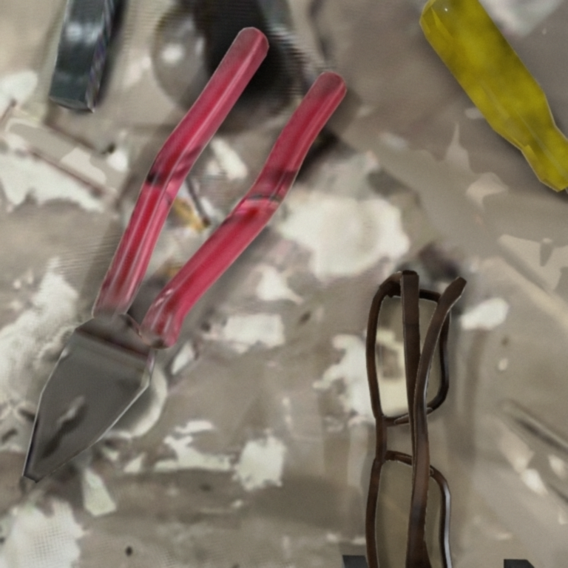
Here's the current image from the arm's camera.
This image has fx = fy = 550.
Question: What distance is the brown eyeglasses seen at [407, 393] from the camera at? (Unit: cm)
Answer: 21.0 cm.

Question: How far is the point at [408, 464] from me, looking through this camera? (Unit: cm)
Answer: 22.6 cm.

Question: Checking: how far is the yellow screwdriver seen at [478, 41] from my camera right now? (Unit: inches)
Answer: 8.7 in.

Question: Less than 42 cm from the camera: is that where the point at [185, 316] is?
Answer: Yes.

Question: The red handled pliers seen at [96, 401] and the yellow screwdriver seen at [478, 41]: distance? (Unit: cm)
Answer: 21.5 cm.

